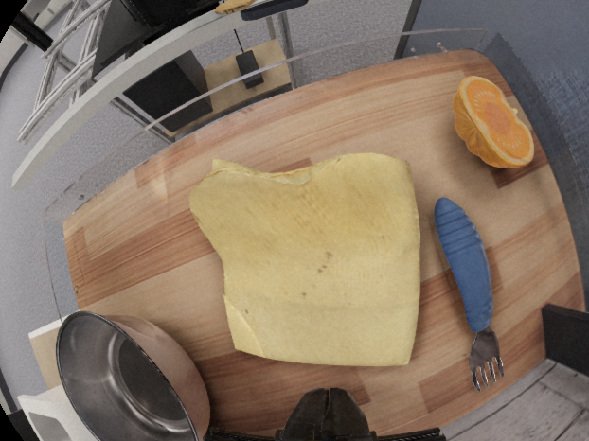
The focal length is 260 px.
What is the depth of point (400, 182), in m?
0.112
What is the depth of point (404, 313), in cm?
12.6
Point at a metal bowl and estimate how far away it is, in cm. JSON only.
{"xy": [114, 388], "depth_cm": 12.2}
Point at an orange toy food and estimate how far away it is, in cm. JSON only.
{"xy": [472, 109], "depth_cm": 11.2}
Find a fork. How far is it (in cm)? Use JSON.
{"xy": [449, 215], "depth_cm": 12.7}
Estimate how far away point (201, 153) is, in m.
0.146
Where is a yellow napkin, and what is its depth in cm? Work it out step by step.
Location: (330, 255)
Opposite edges: (223, 265), (419, 258)
Span in pixels = √((419 - 223)² + (265 - 258)²) = 196 px
Actual span ≈ 10.4 cm
Depth = focal length · actual span / span in pixels = 260 · 10.4 / 196 = 13.8 cm
